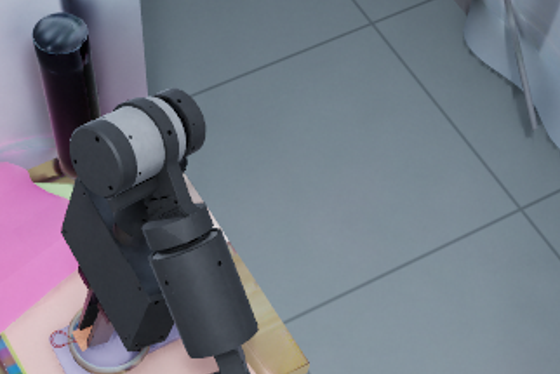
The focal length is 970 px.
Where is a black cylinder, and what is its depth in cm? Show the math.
Position in the image: (79, 94)
Opposite edges: (45, 100), (97, 90)
Size in pixels = sqrt((97 - 45)**2 + (100 - 90)**2) = 53 px
Real size ~ 5.8 cm
Depth = focal length * real size / size in pixels = 970 * 5.8 / 53 = 106.2 cm
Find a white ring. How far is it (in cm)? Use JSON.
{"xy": [73, 324], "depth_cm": 106.5}
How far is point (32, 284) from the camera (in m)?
1.101
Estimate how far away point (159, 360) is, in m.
1.066
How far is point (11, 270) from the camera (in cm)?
110.7
